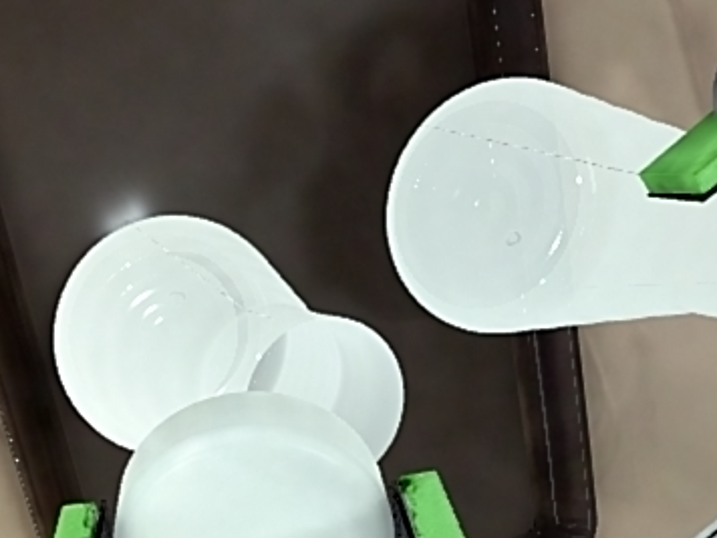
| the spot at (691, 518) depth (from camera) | 537 millimetres |
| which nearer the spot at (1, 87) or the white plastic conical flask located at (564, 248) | the white plastic conical flask located at (564, 248) |
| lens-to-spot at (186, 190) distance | 368 millimetres |
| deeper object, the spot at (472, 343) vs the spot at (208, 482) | the spot at (472, 343) |
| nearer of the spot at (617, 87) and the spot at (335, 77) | the spot at (335, 77) |
